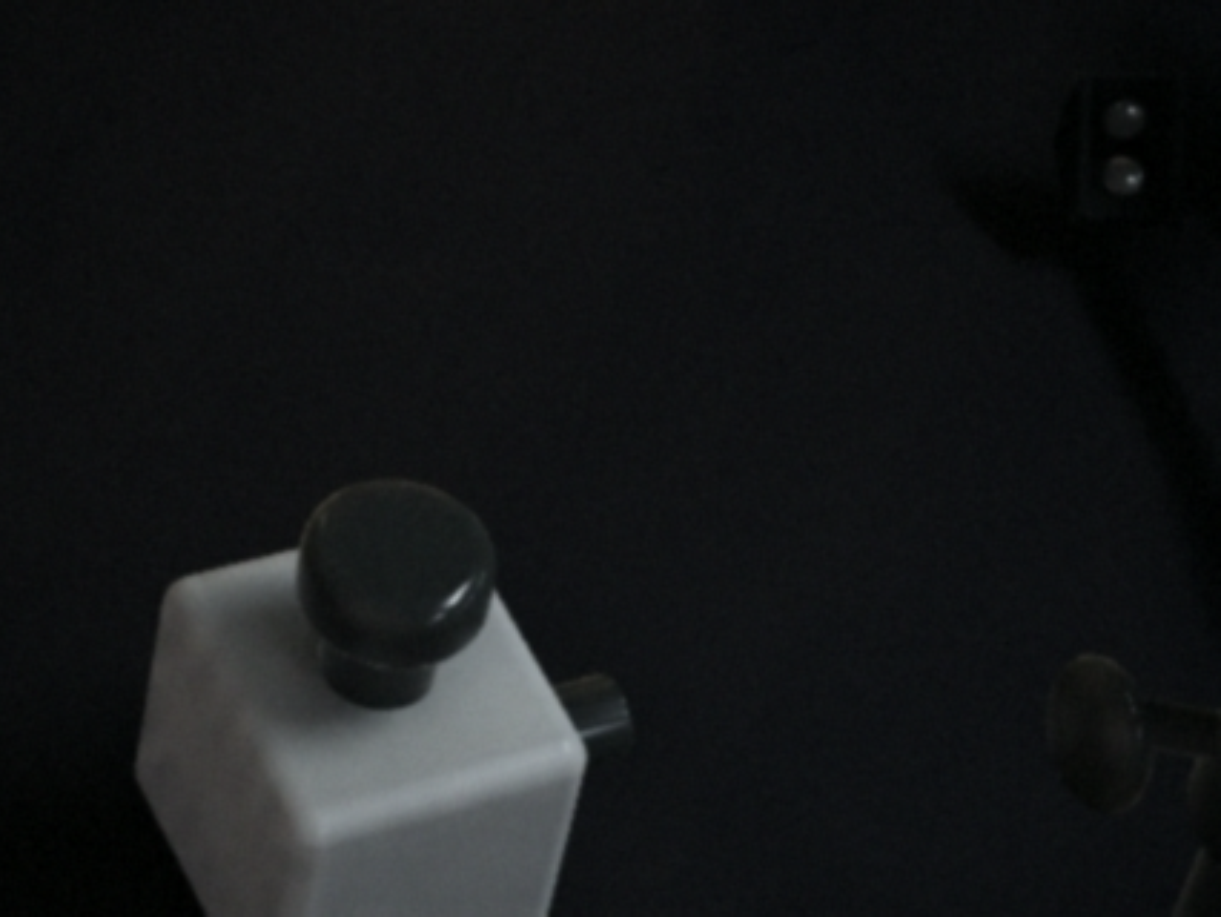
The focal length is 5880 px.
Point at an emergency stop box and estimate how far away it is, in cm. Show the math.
Position in the image: (399, 743)
Endpoints: (146, 699), (624, 699)
Span in the image = 624 - 146 = 478 px
Real span ≈ 10.7 cm
Distance from the camera = focal length * real span / span in the image = 5880 * 10.7 / 478 = 131.6 cm
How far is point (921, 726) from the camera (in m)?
1.397
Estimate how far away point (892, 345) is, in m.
1.477
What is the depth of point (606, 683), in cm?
131.3
